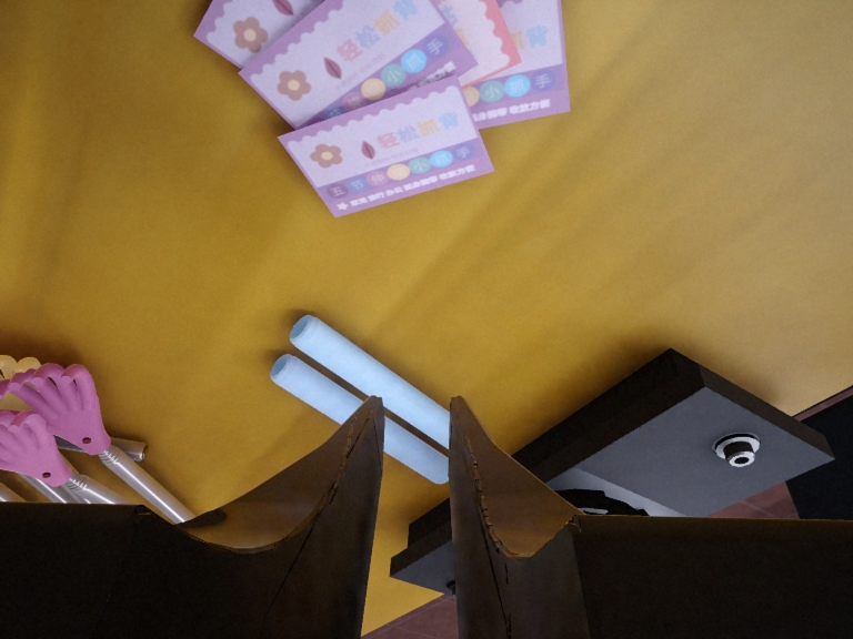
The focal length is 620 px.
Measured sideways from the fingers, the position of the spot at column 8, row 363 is 0.16 meters to the left.
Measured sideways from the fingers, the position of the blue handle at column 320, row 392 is 0.04 meters to the left.
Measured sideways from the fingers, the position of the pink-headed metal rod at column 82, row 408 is 0.14 meters to the left.
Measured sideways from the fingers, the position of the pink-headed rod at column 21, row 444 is 0.17 meters to the left.
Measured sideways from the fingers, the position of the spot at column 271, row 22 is 0.04 meters to the left.
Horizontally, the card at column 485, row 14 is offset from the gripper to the right.
